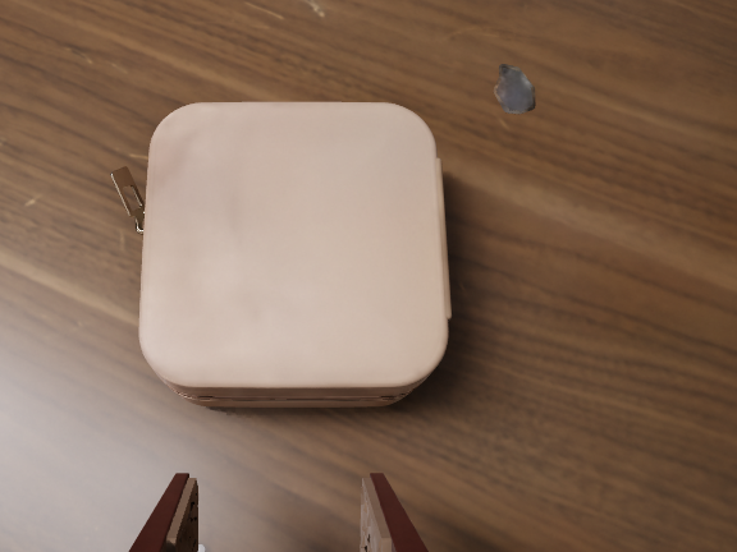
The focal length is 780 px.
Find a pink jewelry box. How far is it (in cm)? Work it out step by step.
Location: (260, 274)
Endpoints: (142, 254), (447, 254)
Apparent size = 447 - 142 = 305 px
Real size ≈ 9.8 cm
Depth = focal length · real size / apparent size = 780 · 9.8 / 305 = 25.1 cm
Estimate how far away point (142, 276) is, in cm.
25.0
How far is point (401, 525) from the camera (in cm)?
16.5
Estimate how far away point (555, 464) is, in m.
0.28
